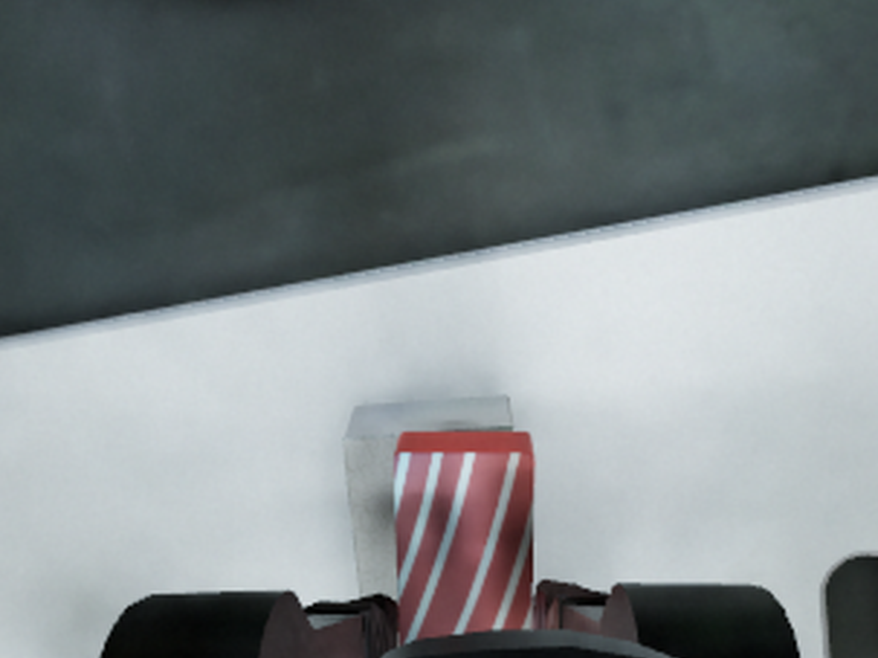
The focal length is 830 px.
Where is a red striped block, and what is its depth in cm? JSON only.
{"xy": [473, 497], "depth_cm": 15.4}
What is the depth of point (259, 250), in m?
0.20
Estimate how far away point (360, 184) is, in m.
0.20
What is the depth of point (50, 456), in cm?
20.5
